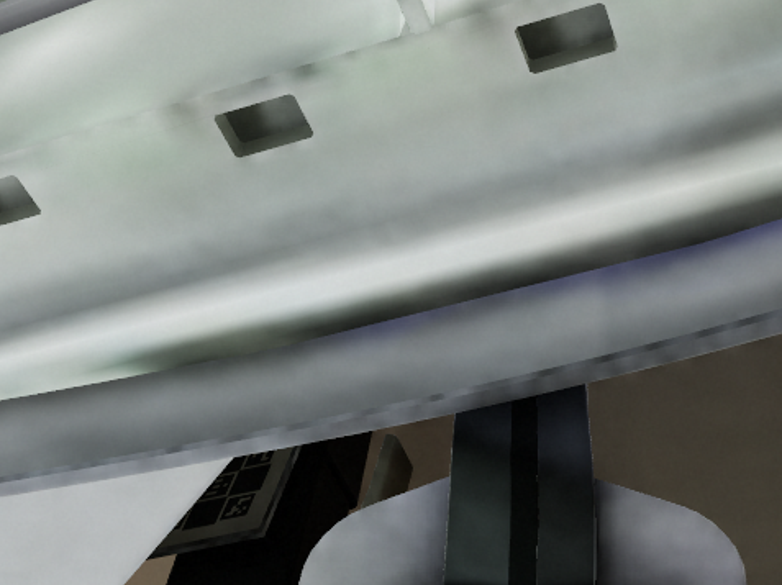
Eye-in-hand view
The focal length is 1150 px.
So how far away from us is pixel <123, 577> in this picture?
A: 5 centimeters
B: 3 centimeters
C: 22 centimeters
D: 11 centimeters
C
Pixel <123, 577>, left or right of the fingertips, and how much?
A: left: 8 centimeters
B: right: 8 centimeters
A
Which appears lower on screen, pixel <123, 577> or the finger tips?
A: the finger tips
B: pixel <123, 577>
B
